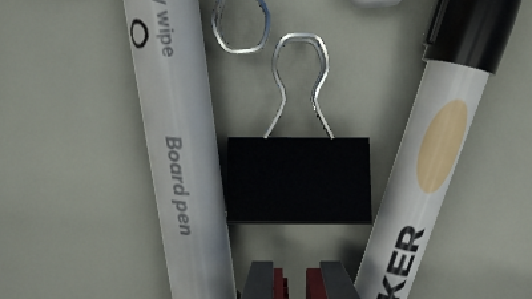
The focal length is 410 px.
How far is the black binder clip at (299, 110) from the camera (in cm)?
9.2
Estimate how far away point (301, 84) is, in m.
0.104
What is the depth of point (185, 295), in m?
0.097
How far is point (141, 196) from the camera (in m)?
0.111
